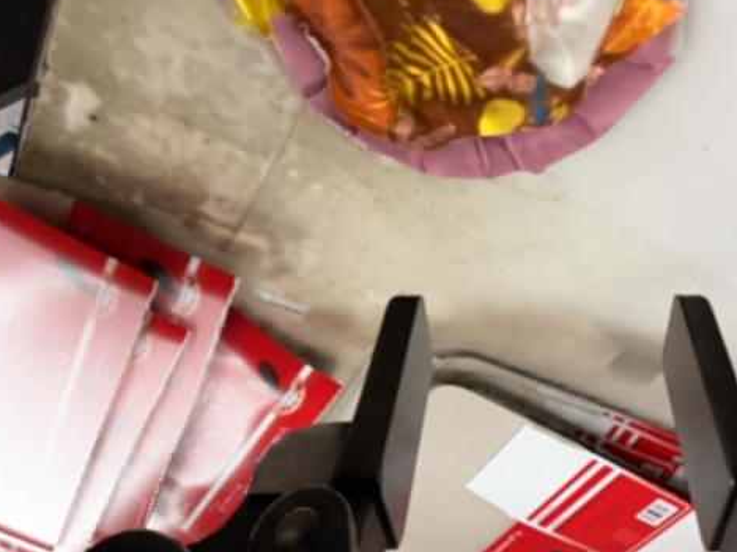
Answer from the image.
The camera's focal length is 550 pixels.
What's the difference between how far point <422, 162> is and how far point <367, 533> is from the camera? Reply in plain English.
20 cm farther.

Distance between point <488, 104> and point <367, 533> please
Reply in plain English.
Estimated: 20 cm.

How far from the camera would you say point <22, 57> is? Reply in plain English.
I'd estimate 86 cm.

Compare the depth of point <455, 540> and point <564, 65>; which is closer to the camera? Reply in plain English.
The closer one is point <564, 65>.

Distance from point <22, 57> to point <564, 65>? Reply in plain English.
I'd say 84 cm.

